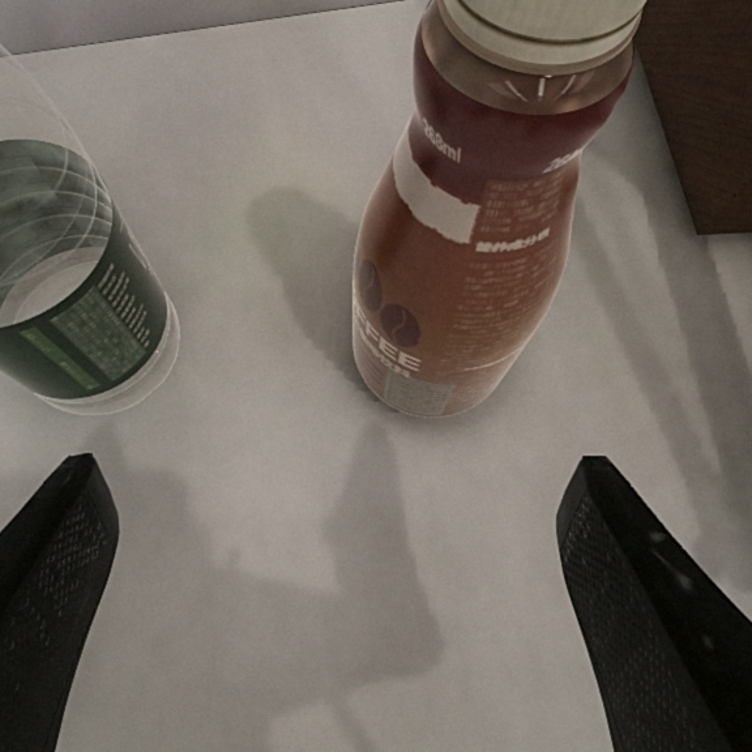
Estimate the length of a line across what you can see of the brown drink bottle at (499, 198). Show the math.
True span ≈ 4.4 cm
Edge pixels: (386, 166), (572, 220)
Apparent span = sqrt((572 - 386)^2 + (220 - 166)^2) = 194 px
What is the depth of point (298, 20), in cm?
30.2
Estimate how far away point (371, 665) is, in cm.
19.4
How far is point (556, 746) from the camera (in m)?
0.19
